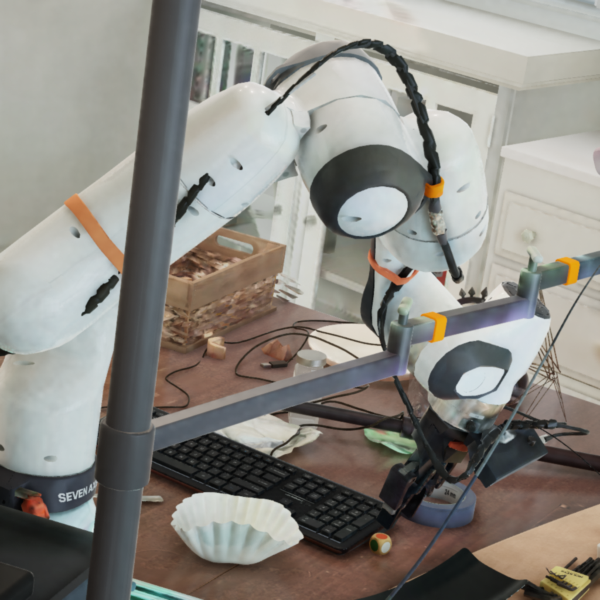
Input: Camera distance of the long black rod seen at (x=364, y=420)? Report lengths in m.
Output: About 2.59 m
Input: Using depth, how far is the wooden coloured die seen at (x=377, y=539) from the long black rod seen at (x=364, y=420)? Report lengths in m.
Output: About 0.33 m
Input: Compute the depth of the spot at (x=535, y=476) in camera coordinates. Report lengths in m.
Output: About 2.59 m
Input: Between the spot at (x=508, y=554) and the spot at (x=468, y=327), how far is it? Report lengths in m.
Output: About 0.71 m
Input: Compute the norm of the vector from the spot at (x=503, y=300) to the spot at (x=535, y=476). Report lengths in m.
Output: About 0.89 m
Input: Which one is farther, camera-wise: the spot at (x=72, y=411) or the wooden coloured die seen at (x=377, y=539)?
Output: The wooden coloured die seen at (x=377, y=539)
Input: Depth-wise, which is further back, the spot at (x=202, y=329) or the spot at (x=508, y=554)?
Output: The spot at (x=202, y=329)
